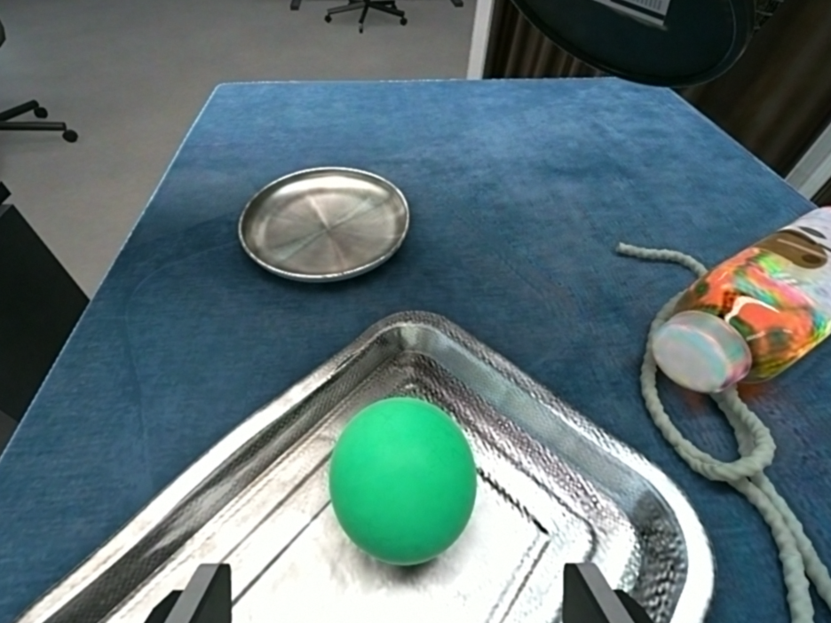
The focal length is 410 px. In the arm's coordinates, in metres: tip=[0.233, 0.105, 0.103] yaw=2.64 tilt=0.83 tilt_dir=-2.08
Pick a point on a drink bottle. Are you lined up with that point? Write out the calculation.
Drink bottle: at (803, 259)
Spot straight below the gripper: (393, 609)
Offset right in the picture ≈ 0.234 m
Offset up in the picture ≈ 0.147 m
Picture right, in the arm's axes = (cos(yaw), sin(yaw)) = (cos(2.64), sin(2.64)) = (-0.877, 0.481)
Picture up, in the arm's axes = (-sin(yaw), cos(yaw)) = (-0.481, -0.877)
Move = offset right × picture right + offset up × picture up = 0.234 × (-0.877, 0.481) + 0.147 × (-0.481, -0.877) = (-0.276, -0.016) m
Target = tip + move = (0.233, 0.105) + (-0.276, -0.016) = (-0.043, 0.089) m
Distance to move = √((-0.276)² + (-0.016)²) = 0.276 m
Lined up (within 0.02 m)? 0.276 ≥ 0.02, so no
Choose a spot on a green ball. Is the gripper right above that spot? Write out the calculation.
Green ball: at (398, 464)
Spot straight below the gripper: (393, 609)
Offset right in the picture ≈ 0.001 m
Offset up in the picture ≈ 0.036 m
Picture right, in the arm's axes = (cos(yaw), sin(yaw)) = (cos(2.64), sin(2.64)) = (-0.877, 0.481)
Picture up, in the arm's axes = (-sin(yaw), cos(yaw)) = (-0.481, -0.877)
Move = offset right × picture right + offset up × picture up = 0.001 × (-0.877, 0.481) + 0.036 × (-0.481, -0.877) = (-0.018, -0.031) m
Target = tip + move = (0.233, 0.105) + (-0.018, -0.031) = (0.215, 0.074) m
Distance to move = √((-0.018)² + (-0.031)²) = 0.036 m
Lined up (within 0.02 m)? 0.036 ≥ 0.02, so no
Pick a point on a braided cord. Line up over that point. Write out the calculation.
Braided cord: at (802, 548)
Spot straight below the gripper: (393, 609)
Offset right in the picture ≈ 0.180 m
Offset up in the picture ≈ 0.019 m
Picture right, in the arm's axes = (cos(yaw), sin(yaw)) = (cos(2.64), sin(2.64)) = (-0.877, 0.481)
Picture up, in the arm's axes = (-sin(yaw), cos(yaw)) = (-0.481, -0.877)
Move = offset right × picture right + offset up × picture up = 0.180 × (-0.877, 0.481) + 0.019 × (-0.481, -0.877) = (-0.167, 0.070) m
Target = tip + move = (0.233, 0.105) + (-0.167, 0.070) = (0.066, 0.175) m
Distance to move = √((-0.167)² + 0.070²) = 0.181 m
Lined up before the move (within 0.02 m)? 0.181 ≥ 0.02, so no
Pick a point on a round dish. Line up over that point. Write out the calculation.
Round dish: at (316, 225)
Spot straight below the gripper: (393, 609)
Offset right in the picture ≈ -0.062 m
Offset up in the picture ≈ 0.246 m
Picture right, in the arm's axes = (cos(yaw), sin(yaw)) = (cos(2.64), sin(2.64)) = (-0.877, 0.481)
Picture up, in the arm's axes = (-sin(yaw), cos(yaw)) = (-0.481, -0.877)
Move = offset right × picture right + offset up × picture up = -0.062 × (-0.877, 0.481) + 0.246 × (-0.481, -0.877) = (-0.064, -0.246) m
Target = tip + move = (0.233, 0.105) + (-0.064, -0.246) = (0.169, -0.141) m
Distance to move = √((-0.064)² + (-0.246)²) = 0.254 m
Lined up before the move (within 0.02 m)? 0.254 ≥ 0.02, so no
